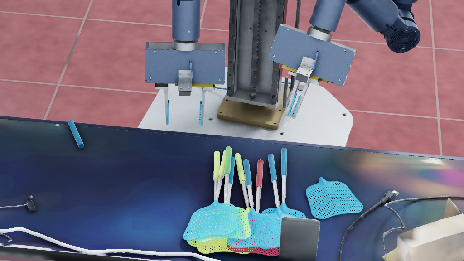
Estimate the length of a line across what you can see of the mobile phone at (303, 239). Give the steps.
True size ≈ 7.0 cm
Edges: (280, 238), (318, 241)
Apparent size = √((318 - 280)² + (241 - 238)²) = 38 px
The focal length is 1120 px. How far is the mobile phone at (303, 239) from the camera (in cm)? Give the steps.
Depth = focal length × true size / apparent size = 1120 × 7.0 / 38 = 206.3 cm
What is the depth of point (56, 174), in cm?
231.0
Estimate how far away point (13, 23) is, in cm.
406.5
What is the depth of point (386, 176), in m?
2.339
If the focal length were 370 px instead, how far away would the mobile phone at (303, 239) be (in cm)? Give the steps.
Depth = focal length × true size / apparent size = 370 × 7.0 / 38 = 68.2 cm
